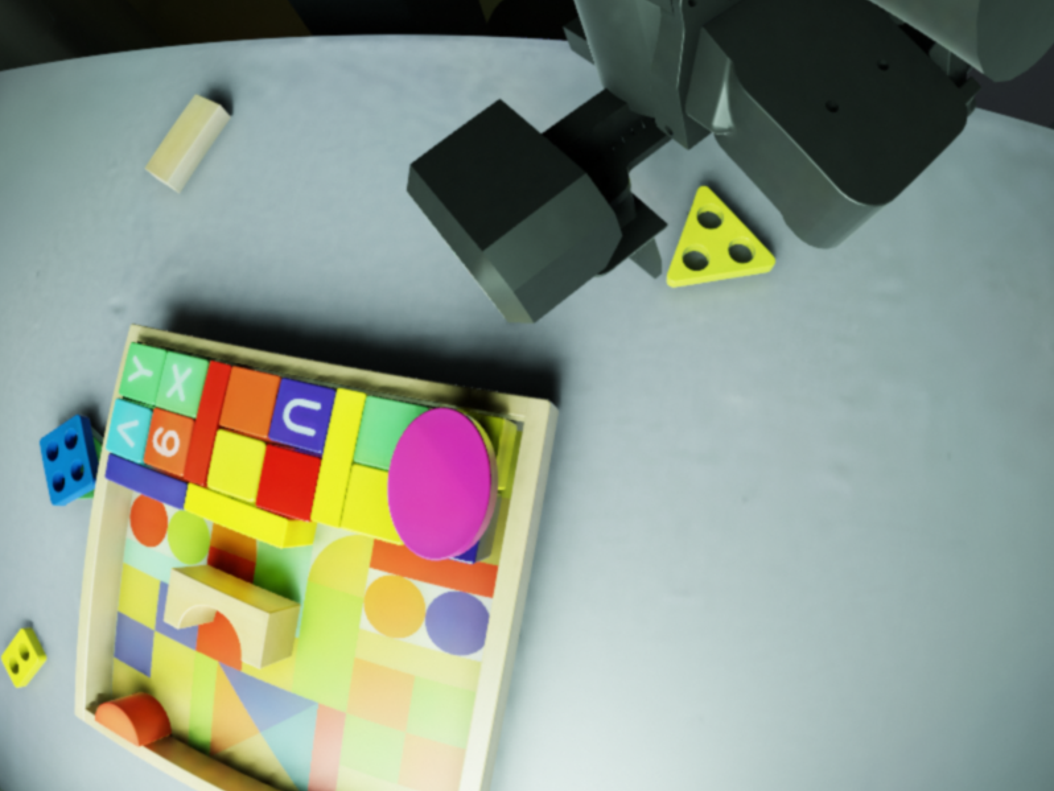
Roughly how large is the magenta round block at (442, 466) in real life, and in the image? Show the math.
Actual size ≈ 5.8 cm
Edges: (442, 407), (442, 559)
Size in the image = 559 - 407 = 152 px
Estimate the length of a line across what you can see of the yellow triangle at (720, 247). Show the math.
Actual size ≈ 4.5 cm
Edges: (681, 233), (772, 266)
Size in the image = sqrt((772 - 681)^2 + (266 - 233)^2) = 97 px
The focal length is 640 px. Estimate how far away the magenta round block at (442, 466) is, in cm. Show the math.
Distance = focal length * actual size / size in the image = 640 * 5.8 / 152 = 24.4 cm
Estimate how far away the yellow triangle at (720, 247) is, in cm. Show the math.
Distance = focal length * actual size / size in the image = 640 * 4.5 / 97 = 29.7 cm
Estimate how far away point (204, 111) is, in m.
0.353
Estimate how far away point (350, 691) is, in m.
0.251
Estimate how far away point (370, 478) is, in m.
0.249
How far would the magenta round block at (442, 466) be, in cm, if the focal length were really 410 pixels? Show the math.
Distance = focal length * actual size / size in the image = 410 * 5.8 / 152 = 15.6 cm
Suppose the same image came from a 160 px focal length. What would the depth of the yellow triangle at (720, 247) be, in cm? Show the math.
Distance = focal length * actual size / size in the image = 160 * 4.5 / 97 = 7.4 cm
